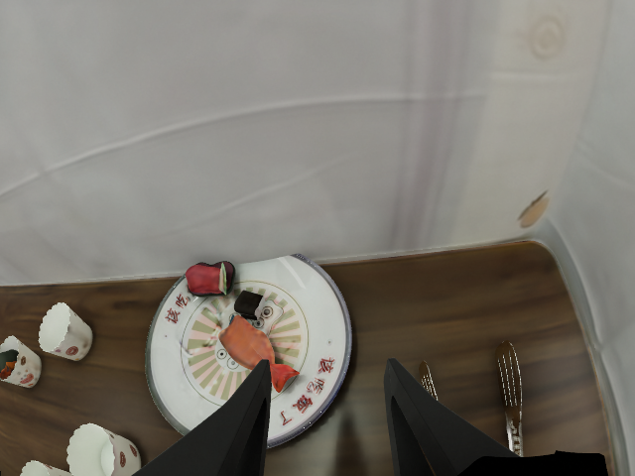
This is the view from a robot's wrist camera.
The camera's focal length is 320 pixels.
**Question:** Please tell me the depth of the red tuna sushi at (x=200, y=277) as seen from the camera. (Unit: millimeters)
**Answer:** Approx. 287 mm

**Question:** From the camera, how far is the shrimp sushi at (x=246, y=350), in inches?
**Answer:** Approx. 9.3 in

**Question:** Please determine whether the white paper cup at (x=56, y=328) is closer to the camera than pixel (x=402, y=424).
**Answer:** Nope

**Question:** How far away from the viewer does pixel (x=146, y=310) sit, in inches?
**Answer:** Approx. 12.4 in

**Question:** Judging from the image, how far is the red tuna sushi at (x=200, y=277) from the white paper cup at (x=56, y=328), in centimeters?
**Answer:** Approx. 21.7 cm

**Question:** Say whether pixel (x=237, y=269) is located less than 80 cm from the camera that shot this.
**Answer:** Yep

